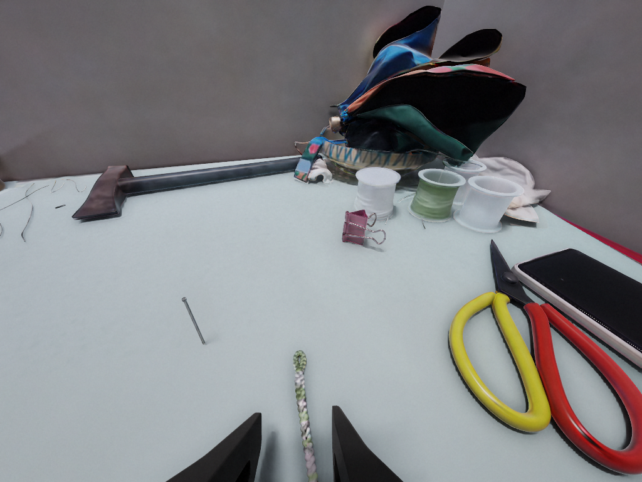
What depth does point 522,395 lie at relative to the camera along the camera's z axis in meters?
0.12

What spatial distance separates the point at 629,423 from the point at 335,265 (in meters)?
0.18

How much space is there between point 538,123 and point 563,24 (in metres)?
0.09

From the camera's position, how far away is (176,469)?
9.6cm

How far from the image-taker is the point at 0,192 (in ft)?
0.99

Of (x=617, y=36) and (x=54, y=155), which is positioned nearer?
(x=617, y=36)

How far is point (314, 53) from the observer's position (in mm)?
346

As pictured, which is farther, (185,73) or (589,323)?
(185,73)

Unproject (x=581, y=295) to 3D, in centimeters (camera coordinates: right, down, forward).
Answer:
(18.9, 3.9, 15.7)

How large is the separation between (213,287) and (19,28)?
0.40 m

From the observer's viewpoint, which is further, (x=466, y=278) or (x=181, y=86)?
(x=181, y=86)

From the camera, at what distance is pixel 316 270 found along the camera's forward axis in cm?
19.1

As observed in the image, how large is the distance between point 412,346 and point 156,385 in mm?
152

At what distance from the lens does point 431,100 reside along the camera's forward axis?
0.25m

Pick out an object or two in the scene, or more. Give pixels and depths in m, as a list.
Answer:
- green thread spool [436,207]: 0.242 m
- crumpled multicolour fabric [409,96]: 0.253 m
- black phone [577,280]: 0.168 m
- empty white spool [489,195]: 0.216 m
- hammer [101,200]: 0.256 m

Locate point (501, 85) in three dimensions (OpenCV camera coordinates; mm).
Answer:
(193, -167, 232)

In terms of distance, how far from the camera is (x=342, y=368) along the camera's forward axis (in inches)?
5.07

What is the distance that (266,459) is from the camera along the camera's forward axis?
99 millimetres
